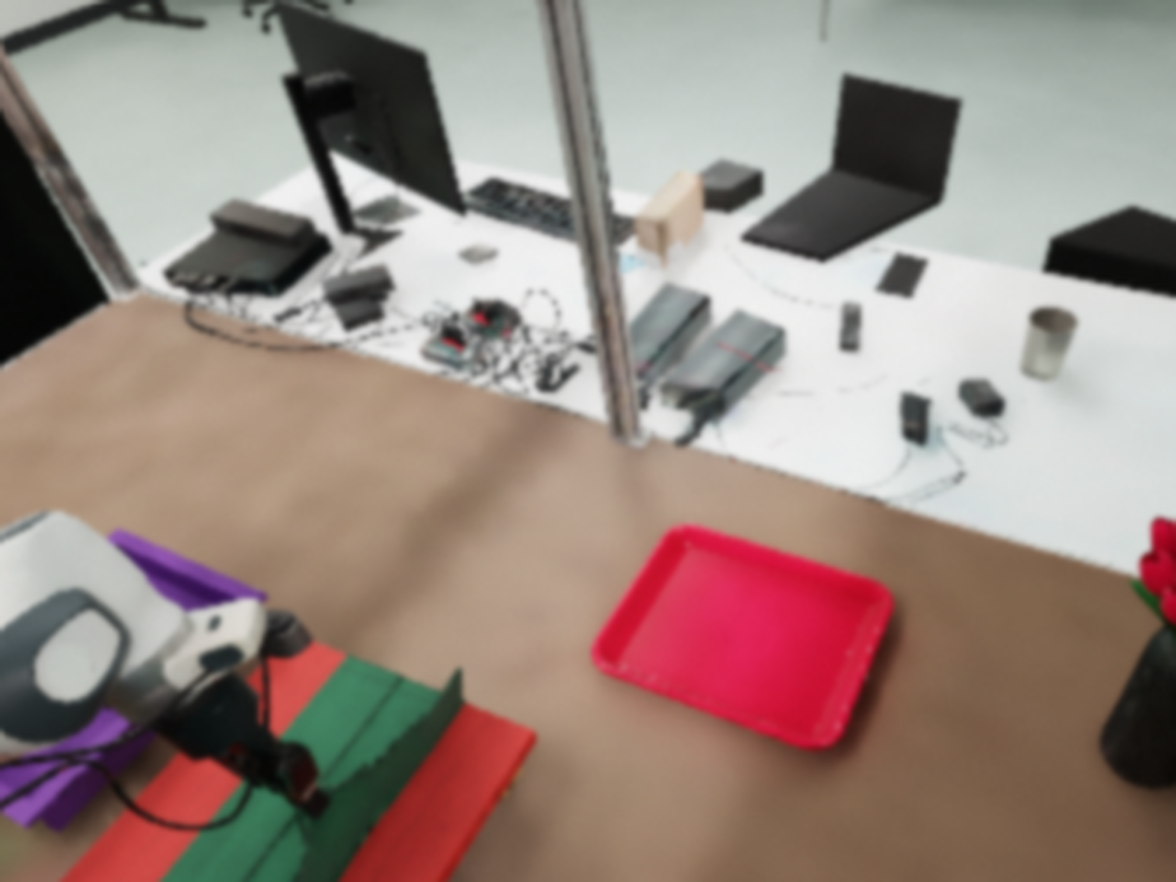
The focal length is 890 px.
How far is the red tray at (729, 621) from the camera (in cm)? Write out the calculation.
Physical span: about 33.8 cm
Opposite edges: (630, 586), (867, 676)
Span in the image = sqrt((867 - 630)^2 + (676 - 586)^2) = 254 px
Depth = focal length * physical span / span in the image = 890 * 33.8 / 254 = 118.4 cm
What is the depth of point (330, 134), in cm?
204.4
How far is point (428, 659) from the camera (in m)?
1.168
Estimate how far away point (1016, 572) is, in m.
1.228
